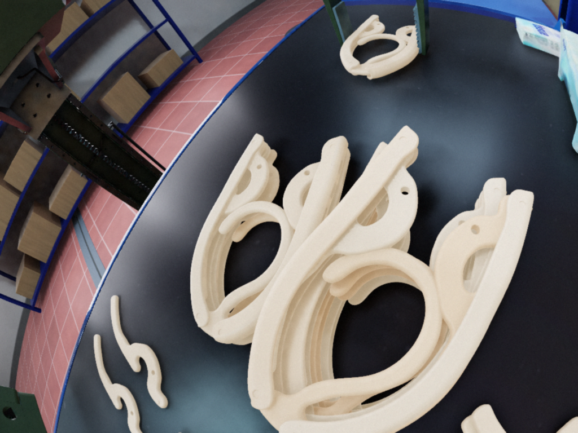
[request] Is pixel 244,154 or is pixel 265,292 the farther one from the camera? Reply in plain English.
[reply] It would be pixel 244,154.
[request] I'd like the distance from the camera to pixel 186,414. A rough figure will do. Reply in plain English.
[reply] Approximately 11 cm.
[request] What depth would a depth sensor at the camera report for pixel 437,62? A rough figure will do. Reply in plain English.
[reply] Around 17 cm.
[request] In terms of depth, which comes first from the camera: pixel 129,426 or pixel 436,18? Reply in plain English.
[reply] Closer: pixel 129,426
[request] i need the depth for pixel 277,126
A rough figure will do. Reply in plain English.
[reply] The depth is 20 cm.
